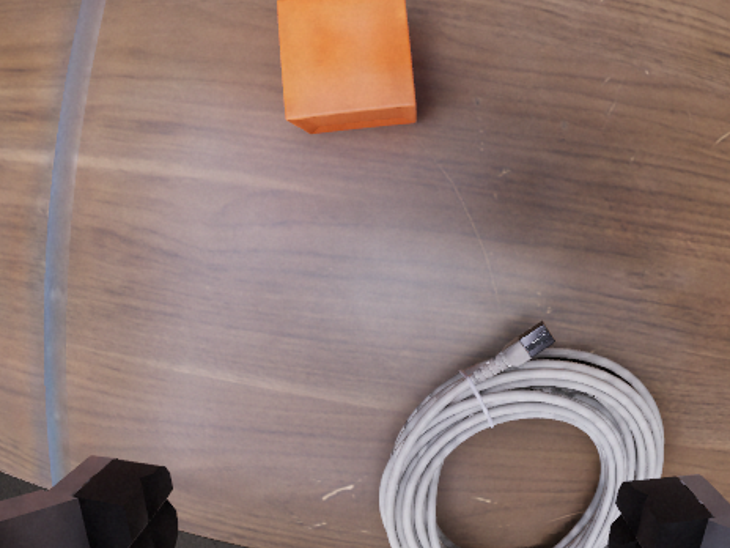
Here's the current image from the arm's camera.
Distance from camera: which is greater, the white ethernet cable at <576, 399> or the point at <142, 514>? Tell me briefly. The white ethernet cable at <576, 399> is the farther one.
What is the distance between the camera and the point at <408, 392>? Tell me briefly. Around 11.2 inches.
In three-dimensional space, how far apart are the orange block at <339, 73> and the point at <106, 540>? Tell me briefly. Around 7.5 inches, point to point.
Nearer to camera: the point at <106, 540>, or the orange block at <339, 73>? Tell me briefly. The point at <106, 540> is closer.
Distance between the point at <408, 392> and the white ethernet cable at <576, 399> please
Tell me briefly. Around 3.4 inches, point to point.
